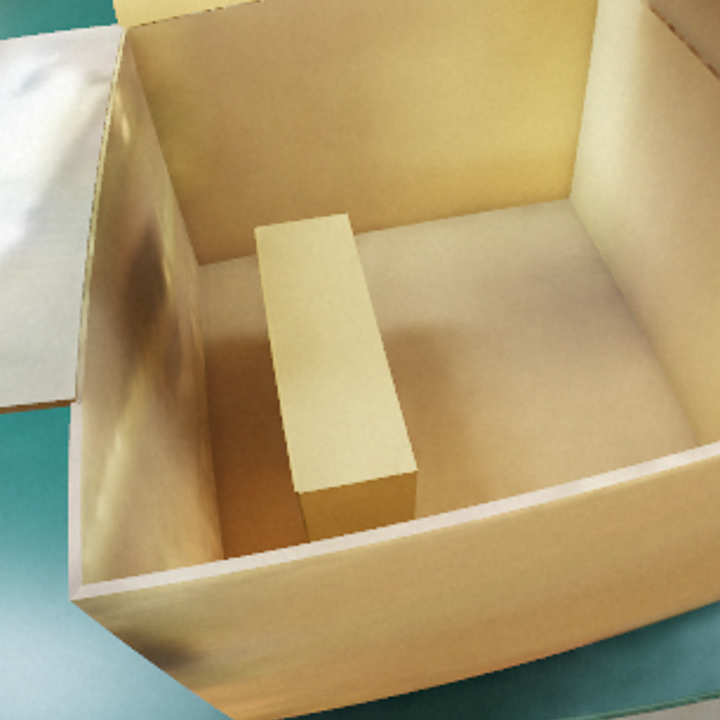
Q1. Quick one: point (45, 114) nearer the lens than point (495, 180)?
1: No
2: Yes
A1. 2: Yes

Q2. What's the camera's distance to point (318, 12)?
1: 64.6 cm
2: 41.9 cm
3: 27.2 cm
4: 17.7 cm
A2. 2: 41.9 cm

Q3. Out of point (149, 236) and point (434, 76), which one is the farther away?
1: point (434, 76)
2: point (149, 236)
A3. 1: point (434, 76)

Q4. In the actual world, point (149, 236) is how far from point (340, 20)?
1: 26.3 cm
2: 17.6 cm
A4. 2: 17.6 cm

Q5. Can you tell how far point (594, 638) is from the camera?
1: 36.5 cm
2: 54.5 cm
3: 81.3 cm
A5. 1: 36.5 cm

